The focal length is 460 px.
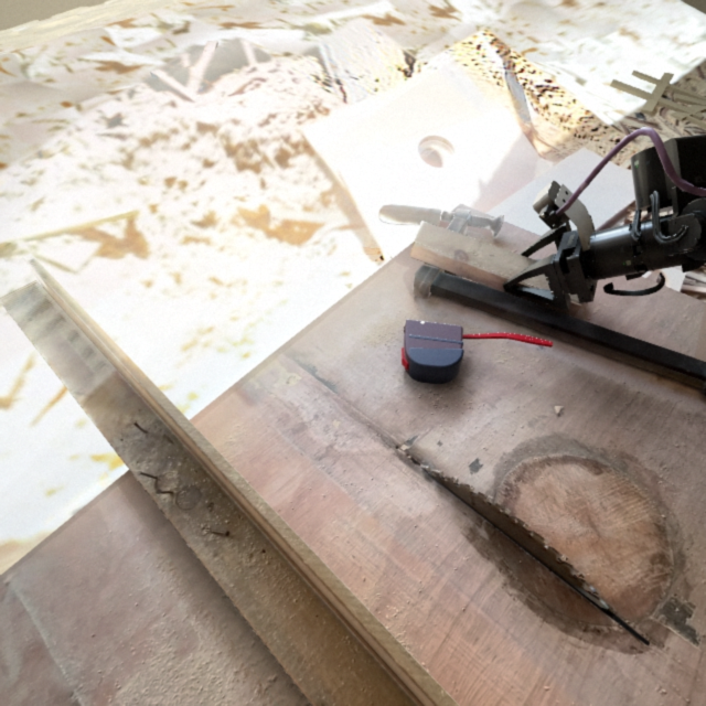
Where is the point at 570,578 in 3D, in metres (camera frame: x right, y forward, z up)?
(0.188, 0.402, -0.195)

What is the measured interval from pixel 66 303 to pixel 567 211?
603mm

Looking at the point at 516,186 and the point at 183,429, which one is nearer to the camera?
the point at 183,429

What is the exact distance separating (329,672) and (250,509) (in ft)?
0.45

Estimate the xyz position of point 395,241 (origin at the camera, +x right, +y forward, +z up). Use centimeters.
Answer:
(15.4, 168.0, 40.5)

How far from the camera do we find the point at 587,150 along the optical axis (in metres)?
1.64

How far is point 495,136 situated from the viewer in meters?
1.91

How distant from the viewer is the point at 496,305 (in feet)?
1.96

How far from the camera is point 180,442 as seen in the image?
18.97 inches

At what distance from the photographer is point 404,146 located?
183.9 centimetres

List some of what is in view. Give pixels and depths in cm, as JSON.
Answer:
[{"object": "long wooden strip", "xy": [310, 596], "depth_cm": 38.2}, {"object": "saw blade", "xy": [513, 530], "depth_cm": 42.3}]

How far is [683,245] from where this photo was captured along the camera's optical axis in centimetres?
43.7

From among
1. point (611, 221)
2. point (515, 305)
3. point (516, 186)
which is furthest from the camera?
point (516, 186)

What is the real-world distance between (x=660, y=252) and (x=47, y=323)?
2.421ft

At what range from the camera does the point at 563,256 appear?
0.54 m

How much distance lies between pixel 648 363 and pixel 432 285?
0.27m

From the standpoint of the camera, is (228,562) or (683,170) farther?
(683,170)

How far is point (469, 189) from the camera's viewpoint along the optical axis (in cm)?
178.6
